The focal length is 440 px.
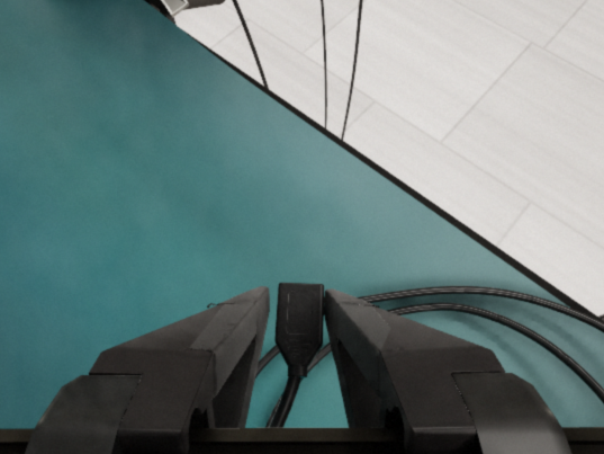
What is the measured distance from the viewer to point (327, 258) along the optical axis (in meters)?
0.266

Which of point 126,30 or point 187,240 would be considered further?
point 126,30

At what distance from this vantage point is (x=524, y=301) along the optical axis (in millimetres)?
246

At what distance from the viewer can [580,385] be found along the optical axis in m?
0.234

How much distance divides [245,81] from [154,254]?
0.145m

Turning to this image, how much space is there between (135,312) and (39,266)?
0.068 metres

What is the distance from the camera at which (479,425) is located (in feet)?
0.239

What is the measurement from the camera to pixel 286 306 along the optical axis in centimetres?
15.6

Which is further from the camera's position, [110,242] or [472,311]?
[110,242]

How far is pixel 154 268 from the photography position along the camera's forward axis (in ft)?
0.854

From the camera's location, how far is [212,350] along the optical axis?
9.0 centimetres

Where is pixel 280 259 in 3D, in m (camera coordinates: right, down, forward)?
(-0.013, 0.020, 0.265)

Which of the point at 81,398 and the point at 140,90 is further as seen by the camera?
the point at 140,90

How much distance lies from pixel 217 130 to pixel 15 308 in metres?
0.168

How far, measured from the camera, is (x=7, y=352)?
0.774 ft

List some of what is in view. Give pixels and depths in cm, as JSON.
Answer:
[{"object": "coiled black cable", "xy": [503, 293], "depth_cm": 24.6}]

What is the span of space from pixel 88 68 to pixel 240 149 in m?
0.137

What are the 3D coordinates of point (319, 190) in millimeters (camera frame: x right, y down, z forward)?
(12, -23, 287)
